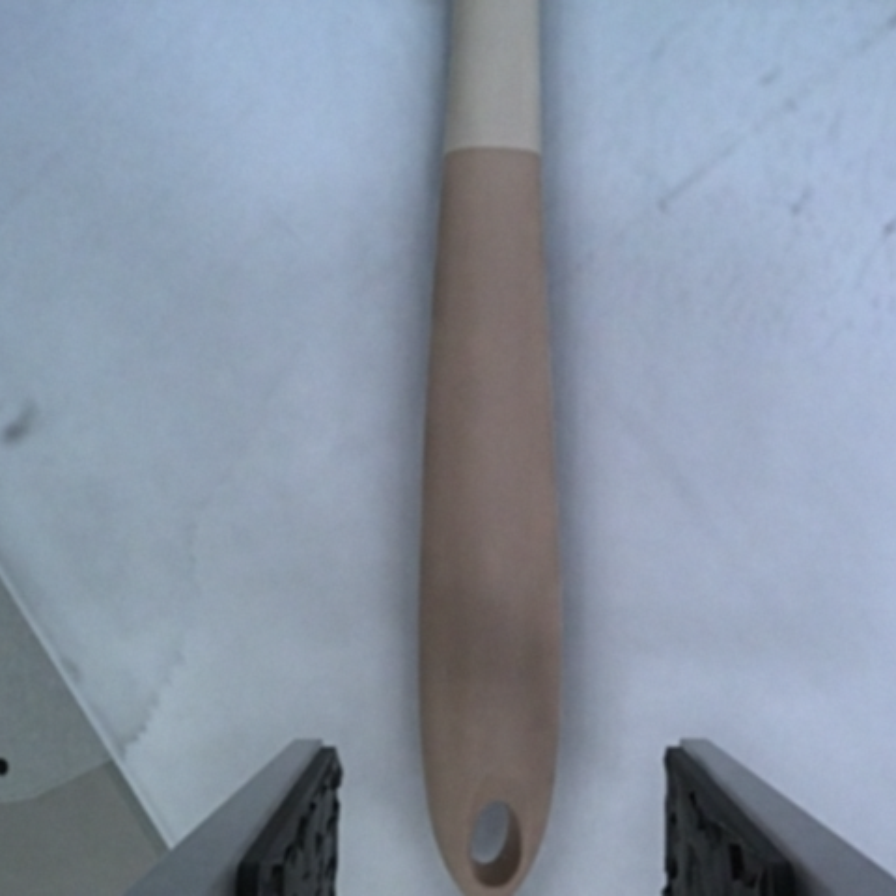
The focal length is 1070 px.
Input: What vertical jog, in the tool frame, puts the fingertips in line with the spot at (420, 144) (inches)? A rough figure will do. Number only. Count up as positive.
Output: +4
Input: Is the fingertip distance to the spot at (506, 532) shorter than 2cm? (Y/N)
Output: N
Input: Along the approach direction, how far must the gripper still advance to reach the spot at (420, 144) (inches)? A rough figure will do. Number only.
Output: 1
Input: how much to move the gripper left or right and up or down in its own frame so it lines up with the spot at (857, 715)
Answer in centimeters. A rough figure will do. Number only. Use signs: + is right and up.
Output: +6, +1
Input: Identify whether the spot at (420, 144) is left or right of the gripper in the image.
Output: left
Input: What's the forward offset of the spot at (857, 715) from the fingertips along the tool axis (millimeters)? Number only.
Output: 22
